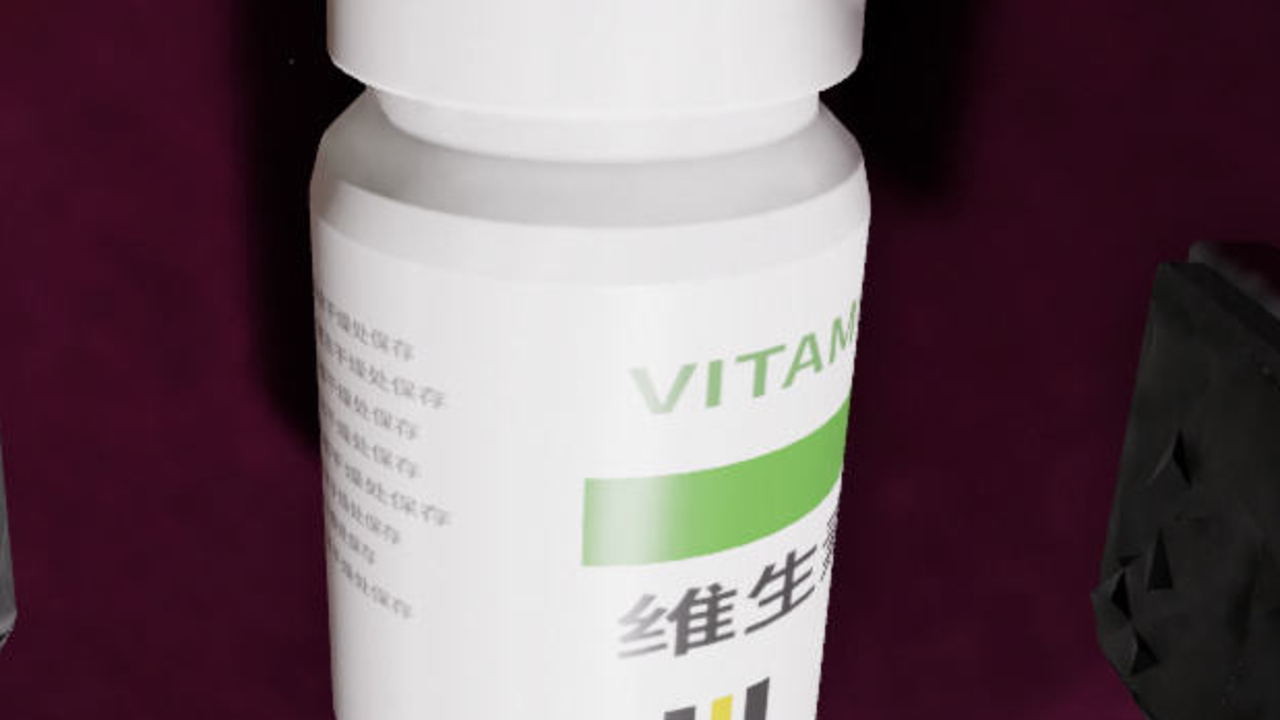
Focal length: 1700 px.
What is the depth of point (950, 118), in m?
0.114
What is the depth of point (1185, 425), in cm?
8.3
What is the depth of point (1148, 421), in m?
0.087
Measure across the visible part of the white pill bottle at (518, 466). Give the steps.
Real size ≈ 3.2 cm
Opposite edges: (323, 463), (841, 473)
Size in pixels = √((841 − 323)² + (473 − 463)²) = 518 px
